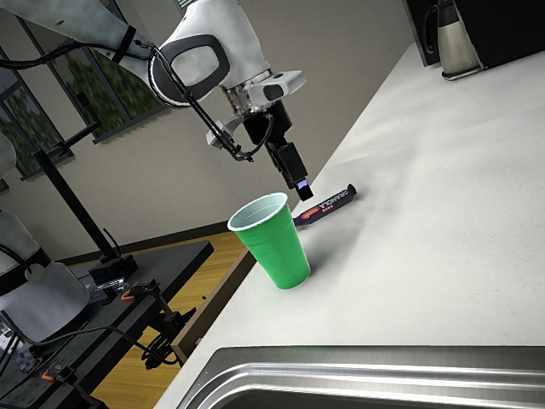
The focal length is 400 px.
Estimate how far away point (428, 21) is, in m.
1.192
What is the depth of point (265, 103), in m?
0.616
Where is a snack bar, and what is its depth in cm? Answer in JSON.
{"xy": [327, 209], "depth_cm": 71.6}
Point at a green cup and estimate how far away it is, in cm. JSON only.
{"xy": [266, 224], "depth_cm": 51.4}
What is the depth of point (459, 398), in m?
0.321
